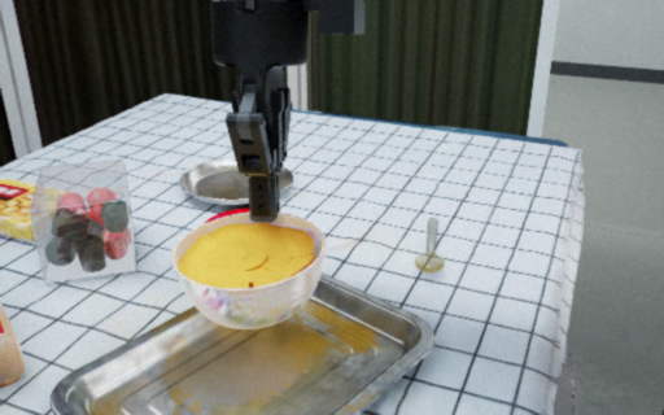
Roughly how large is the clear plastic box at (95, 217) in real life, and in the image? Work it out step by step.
Real size ≈ 9.3 cm
Endpoints: (32, 226), (132, 213)
Size in the image = √((132 − 32)² + (226 − 213)²) = 101 px
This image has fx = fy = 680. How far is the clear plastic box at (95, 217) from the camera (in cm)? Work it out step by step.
Distance = focal length × real size ÷ size in the image = 680 × 9.3 ÷ 101 = 62.6 cm
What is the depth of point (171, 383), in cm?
51.1
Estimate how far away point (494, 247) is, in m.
0.708
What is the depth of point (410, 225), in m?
0.753
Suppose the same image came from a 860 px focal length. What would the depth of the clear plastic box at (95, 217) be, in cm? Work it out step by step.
Distance = focal length × real size ÷ size in the image = 860 × 9.3 ÷ 101 = 79.2 cm
